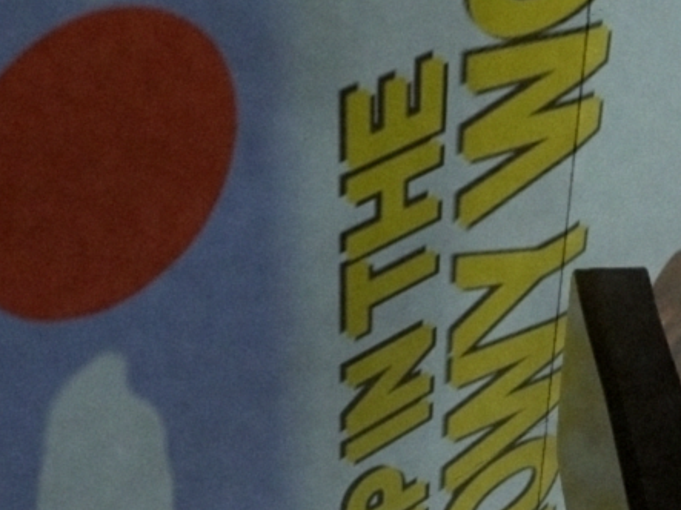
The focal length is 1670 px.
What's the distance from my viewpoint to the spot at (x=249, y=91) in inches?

5.2 inches from the camera.

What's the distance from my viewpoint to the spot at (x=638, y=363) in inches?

5.2 inches from the camera.

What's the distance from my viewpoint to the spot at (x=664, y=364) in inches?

5.1 inches from the camera.

